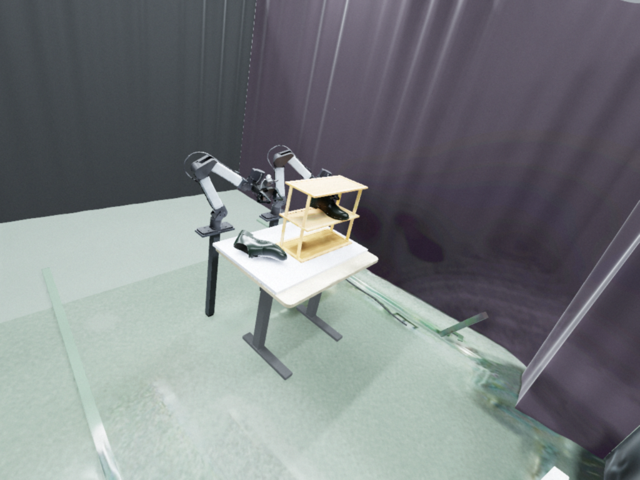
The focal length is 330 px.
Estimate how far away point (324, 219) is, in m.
1.88
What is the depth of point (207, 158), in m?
1.69
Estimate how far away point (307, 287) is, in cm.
163.0
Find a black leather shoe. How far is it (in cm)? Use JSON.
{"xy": [250, 247], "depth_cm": 168.2}
